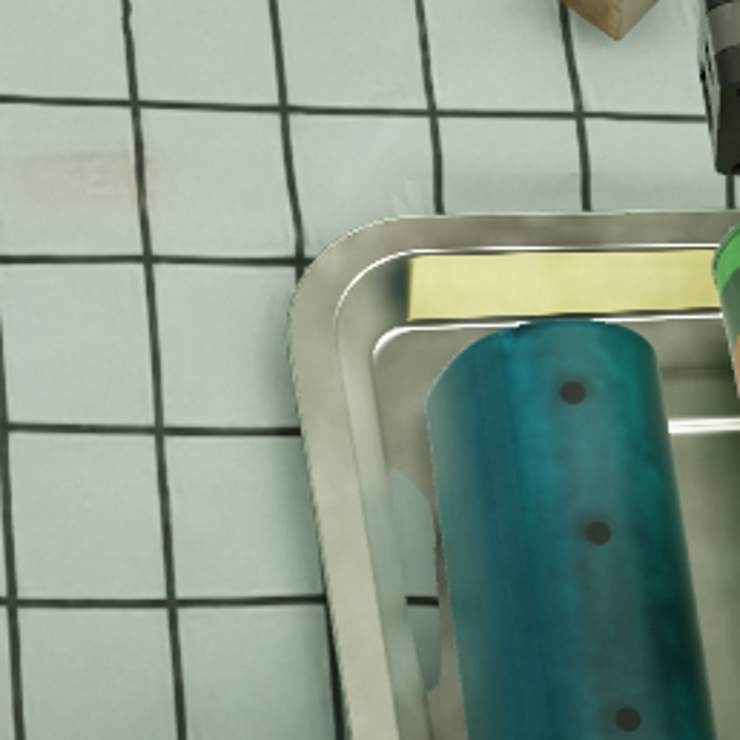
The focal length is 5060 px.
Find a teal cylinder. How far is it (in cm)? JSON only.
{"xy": [555, 666], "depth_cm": 117.2}
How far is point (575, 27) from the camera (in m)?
1.308
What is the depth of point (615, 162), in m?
1.289
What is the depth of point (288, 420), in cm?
123.2
